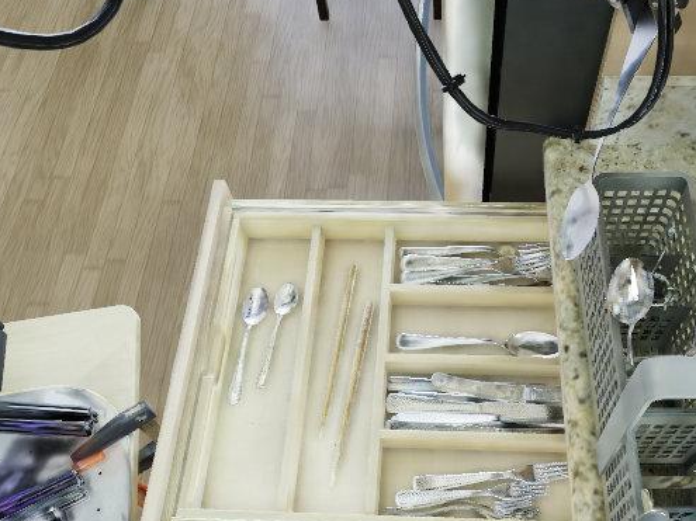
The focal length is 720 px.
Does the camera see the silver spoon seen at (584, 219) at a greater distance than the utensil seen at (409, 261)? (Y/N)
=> N
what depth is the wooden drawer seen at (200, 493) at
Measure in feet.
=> 3 feet
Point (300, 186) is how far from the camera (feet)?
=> 7 feet
